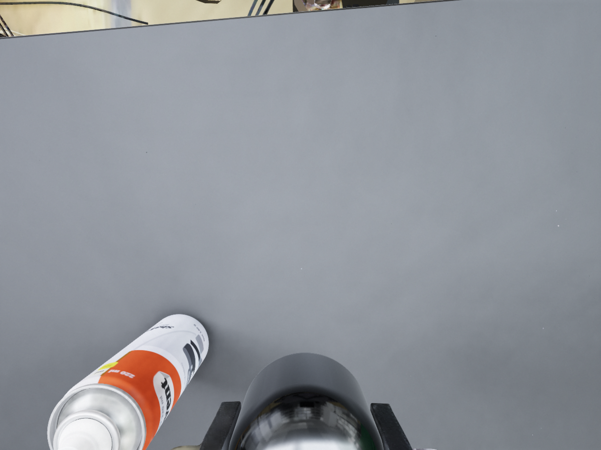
What distance separates point (471, 267) from the camera? Tell me briefly.
Answer: Close to 33.7 cm.
how far away is point (111, 292) from the camera in this shot
Tell me briefly.
Answer: Its depth is about 33.2 cm.
What distance separates point (471, 267) from point (58, 135)? Tell me briefly.
Answer: Roughly 39.0 cm.
